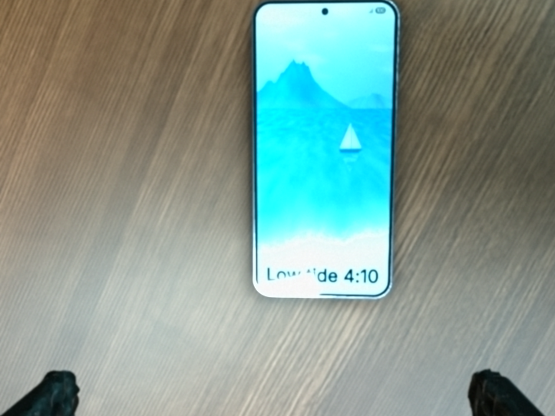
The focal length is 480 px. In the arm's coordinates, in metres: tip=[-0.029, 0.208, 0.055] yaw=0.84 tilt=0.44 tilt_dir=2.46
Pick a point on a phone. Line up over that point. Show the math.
Phone: at (329, 79)
Going straight down, the gripper lands at: (292, 250)
Error right in the picture ≈ 0.017 m
Error up in the picture ≈ 0.085 m
Picture right, in the arm's axes = (cos(yaw), sin(yaw)) = (cos(0.84), sin(0.84)) = (0.667, 0.745)
Picture up, in the arm's axes = (-sin(yaw), cos(yaw)) = (-0.745, 0.667)
Move = error right × picture right + error up × picture up = 0.017 × (0.667, 0.745) + 0.085 × (-0.745, 0.667) = (-0.052, 0.069) m
Target = tip + move = (-0.029, 0.208) + (-0.052, 0.069) = (-0.081, 0.277) m
Distance to move = √((-0.052)² + 0.069²) = 0.086 m
Already lined up (within 0.02 m)? 0.086 ≥ 0.02, so no
